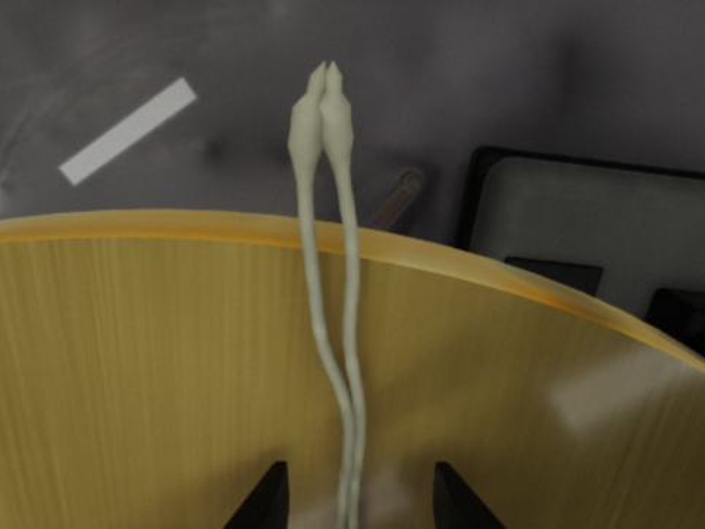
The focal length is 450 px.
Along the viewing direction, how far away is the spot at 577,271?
26.5 in
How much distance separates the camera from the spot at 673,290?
26.8 in
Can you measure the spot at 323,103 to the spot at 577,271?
26.6 in
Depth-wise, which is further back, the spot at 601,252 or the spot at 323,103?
the spot at 601,252
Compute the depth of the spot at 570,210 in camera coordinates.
25.5 in
